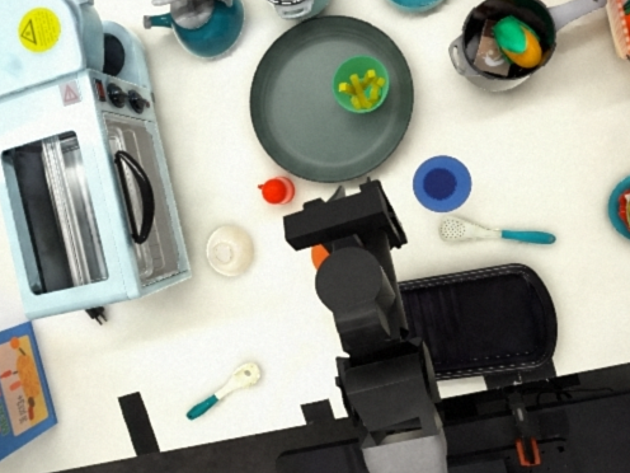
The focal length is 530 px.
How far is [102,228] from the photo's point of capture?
0.69 metres

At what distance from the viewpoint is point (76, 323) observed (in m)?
0.95

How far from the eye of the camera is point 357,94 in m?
0.78

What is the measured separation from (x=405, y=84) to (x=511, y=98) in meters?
0.15

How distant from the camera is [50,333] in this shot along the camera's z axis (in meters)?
0.96

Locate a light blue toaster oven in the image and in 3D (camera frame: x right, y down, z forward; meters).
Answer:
(20, 55), at (-0.400, -0.247, 0.684)

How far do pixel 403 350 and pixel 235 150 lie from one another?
493mm

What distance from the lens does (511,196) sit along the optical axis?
0.79 meters

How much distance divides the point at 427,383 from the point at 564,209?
17.30 inches

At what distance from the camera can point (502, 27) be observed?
2.338ft

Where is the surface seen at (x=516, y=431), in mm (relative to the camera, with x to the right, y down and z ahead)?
(308, 297, 847)

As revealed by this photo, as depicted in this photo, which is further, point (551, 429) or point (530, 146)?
point (551, 429)

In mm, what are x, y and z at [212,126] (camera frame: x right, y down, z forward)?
(-170, -184, 860)

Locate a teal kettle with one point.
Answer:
(215, 42)

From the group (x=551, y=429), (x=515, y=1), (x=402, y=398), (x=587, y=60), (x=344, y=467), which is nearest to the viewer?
(x=402, y=398)

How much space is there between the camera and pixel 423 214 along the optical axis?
2.661 ft

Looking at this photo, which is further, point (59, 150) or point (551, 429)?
point (551, 429)

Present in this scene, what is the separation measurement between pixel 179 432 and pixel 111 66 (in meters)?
0.63

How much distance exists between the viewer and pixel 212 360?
2.960ft
